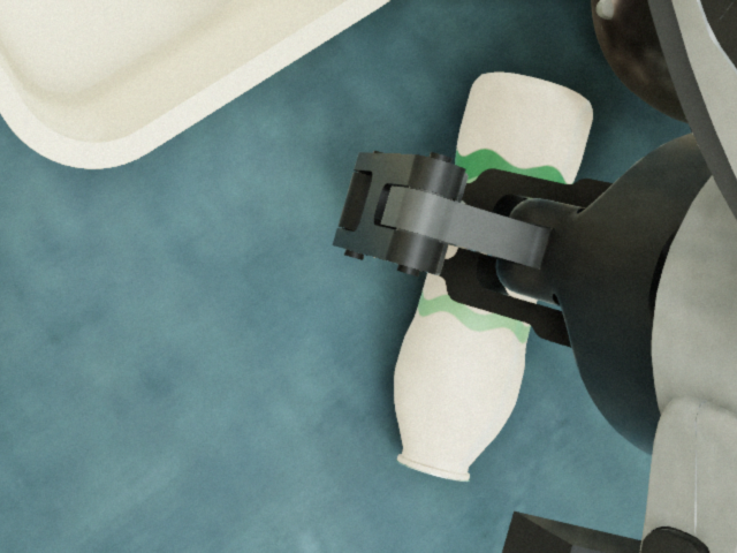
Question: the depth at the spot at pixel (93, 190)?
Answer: 43.3 cm.

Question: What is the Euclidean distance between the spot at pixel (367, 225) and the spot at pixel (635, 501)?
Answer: 18.9 cm.

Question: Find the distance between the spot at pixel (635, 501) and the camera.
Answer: 50.6 cm.

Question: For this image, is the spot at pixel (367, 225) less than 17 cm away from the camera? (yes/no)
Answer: No.

